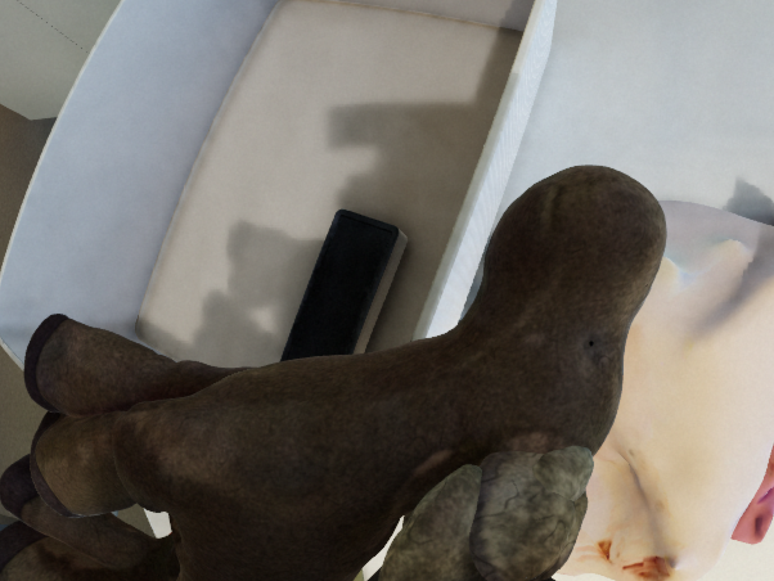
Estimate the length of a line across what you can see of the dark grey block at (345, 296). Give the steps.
Actual size: about 5.4 cm
Endpoints: (308, 282), (380, 310)
Size in pixels = sqrt((380 - 308)^2 + (310 - 282)^2) = 77 px
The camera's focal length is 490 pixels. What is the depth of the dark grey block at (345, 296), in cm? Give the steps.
Depth = focal length * actual size / size in pixels = 490 * 5.4 / 77 = 34.4 cm
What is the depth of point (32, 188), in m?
0.255
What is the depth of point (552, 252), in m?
0.099
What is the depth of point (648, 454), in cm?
24.0
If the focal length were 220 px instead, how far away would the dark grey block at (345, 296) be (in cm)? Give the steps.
Depth = focal length * actual size / size in pixels = 220 * 5.4 / 77 = 15.4 cm
